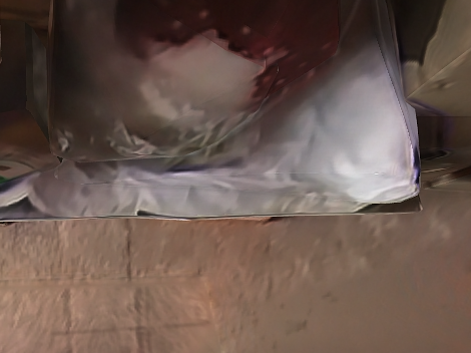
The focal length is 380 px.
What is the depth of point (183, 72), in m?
0.35
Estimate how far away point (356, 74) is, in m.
0.40
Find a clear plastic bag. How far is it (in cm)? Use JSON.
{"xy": [122, 51], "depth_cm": 33.2}
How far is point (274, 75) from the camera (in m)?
0.37
